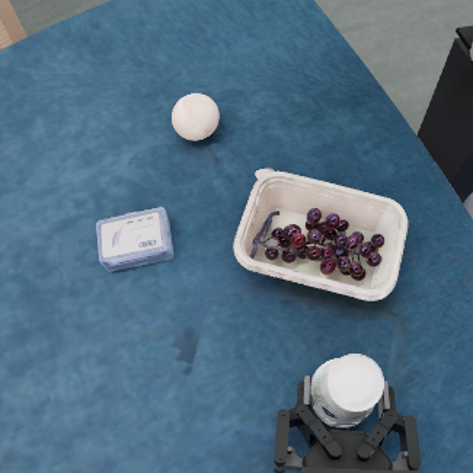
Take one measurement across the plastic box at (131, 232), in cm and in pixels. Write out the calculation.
Physical size ≈ 6.4 cm
Edge pixels: (128, 214), (139, 266)
Size in the image = √((139 − 128)² + (266 − 214)²) = 53 px
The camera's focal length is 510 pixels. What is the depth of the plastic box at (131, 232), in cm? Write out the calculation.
Depth = focal length × physical size / size in the image = 510 × 6.4 / 53 = 61.6 cm
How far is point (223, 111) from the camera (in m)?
0.68
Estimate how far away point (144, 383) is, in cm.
55.6
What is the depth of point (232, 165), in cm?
64.9
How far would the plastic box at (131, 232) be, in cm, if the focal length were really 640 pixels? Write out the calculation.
Depth = focal length × physical size / size in the image = 640 × 6.4 / 53 = 77.3 cm
